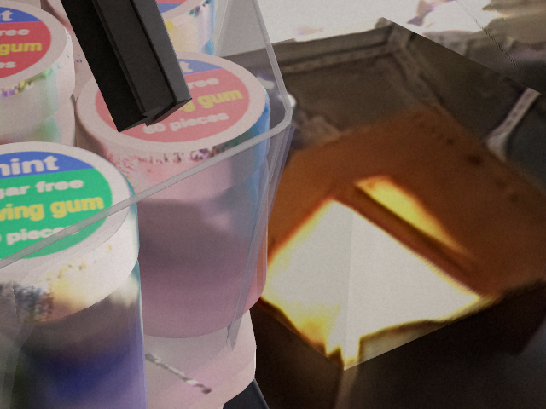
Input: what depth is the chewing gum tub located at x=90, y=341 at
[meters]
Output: 0.31 m
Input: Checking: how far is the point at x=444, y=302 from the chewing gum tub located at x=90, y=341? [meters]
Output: 1.52 m
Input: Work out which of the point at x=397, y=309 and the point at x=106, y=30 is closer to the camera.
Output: the point at x=106, y=30
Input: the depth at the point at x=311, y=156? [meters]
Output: 1.64 m
